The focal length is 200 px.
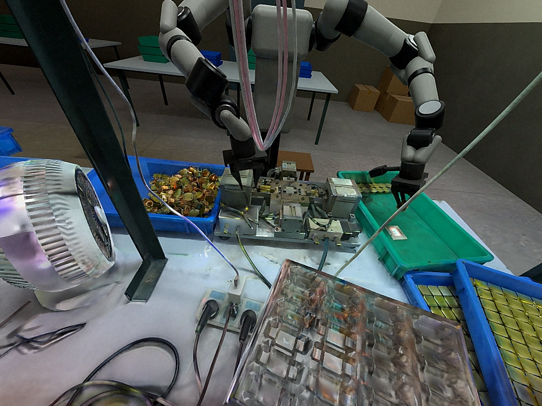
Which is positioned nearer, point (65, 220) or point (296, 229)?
point (65, 220)

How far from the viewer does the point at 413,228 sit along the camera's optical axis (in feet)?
2.354

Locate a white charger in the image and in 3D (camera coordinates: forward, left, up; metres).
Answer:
[238, 292], at (0.420, 0.067, -0.184)

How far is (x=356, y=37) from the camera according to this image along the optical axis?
0.645m

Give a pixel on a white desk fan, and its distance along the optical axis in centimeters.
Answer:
(41, 240), 30.2 centimeters

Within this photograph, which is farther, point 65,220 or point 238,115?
point 238,115

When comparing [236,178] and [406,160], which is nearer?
[236,178]

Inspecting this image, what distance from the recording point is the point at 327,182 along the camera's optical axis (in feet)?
2.198

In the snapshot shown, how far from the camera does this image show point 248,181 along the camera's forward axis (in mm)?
615

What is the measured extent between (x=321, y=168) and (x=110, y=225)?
7.024 ft

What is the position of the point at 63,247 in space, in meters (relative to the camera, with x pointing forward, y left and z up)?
(0.319, 0.326, -0.070)

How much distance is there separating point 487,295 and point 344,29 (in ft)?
2.670

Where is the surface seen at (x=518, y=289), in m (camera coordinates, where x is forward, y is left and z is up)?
(0.491, -0.597, -0.209)

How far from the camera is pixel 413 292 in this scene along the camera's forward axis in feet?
1.633

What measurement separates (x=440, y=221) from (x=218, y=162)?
2039 mm

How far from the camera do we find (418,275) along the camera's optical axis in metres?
0.530

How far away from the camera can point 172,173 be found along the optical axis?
0.777m

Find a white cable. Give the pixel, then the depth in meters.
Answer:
(83, 40), 0.249 meters

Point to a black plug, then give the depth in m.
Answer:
(213, 308), 0.422 m

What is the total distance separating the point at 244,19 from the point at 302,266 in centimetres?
79.6

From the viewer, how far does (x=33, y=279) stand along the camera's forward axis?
31.5 cm

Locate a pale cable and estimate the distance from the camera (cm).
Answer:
(418, 193), 38.4 cm
